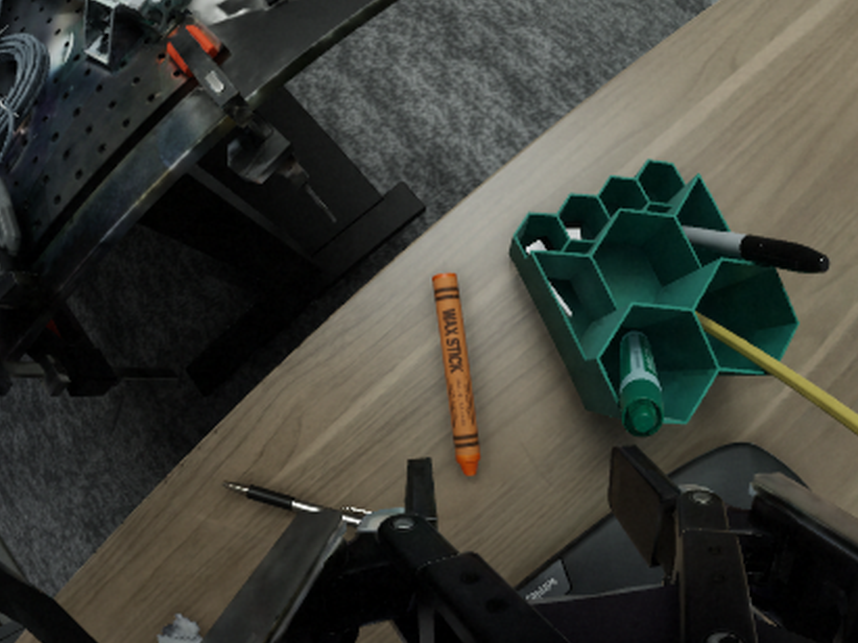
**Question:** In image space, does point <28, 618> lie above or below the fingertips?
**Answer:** Point <28, 618> appears below the fingertips in the frame.

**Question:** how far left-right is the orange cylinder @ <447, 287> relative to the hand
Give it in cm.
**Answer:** Maybe 1.4 cm left.

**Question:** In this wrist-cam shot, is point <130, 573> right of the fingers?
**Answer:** no

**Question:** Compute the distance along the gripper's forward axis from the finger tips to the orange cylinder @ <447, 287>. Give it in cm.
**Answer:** Something like 16.1 cm.

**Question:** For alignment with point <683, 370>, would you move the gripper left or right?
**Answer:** Confirmed: right.

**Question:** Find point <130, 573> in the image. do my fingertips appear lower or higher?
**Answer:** In the image, the fingertips appear higher than point <130, 573>.

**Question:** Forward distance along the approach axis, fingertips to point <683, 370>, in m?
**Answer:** Point <683, 370>: 0.108 m.

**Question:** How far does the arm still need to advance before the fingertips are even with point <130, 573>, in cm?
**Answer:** Roughly 14.8 cm.

